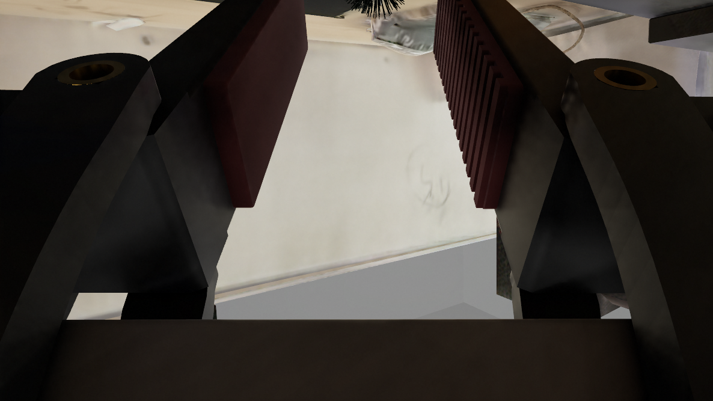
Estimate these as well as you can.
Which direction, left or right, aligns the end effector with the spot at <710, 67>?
Right.

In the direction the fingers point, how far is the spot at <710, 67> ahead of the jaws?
About 227mm.

